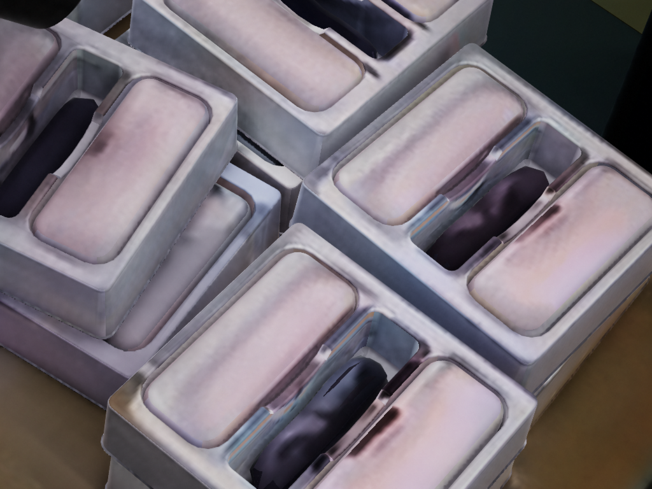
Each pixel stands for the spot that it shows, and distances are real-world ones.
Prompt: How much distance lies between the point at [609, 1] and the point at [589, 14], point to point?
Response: The straight-line distance between the point at [609, 1] and the point at [589, 14] is 0.032 m.

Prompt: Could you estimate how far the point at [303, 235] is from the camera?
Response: From the lens, the point at [303, 235] is about 0.680 m away.

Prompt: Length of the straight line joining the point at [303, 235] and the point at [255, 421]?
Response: The Euclidean distance from the point at [303, 235] to the point at [255, 421] measures 0.090 m.

